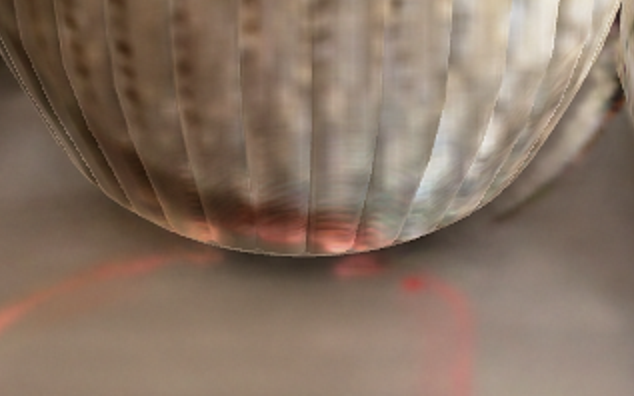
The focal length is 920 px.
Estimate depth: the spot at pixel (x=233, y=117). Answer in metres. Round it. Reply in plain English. The distance between the lens and the spot at pixel (x=233, y=117) is 0.20 metres.
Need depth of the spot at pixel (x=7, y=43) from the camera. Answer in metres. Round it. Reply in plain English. Seen from the camera, the spot at pixel (x=7, y=43) lies at a depth of 0.22 metres.
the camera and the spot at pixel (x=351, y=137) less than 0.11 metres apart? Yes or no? no
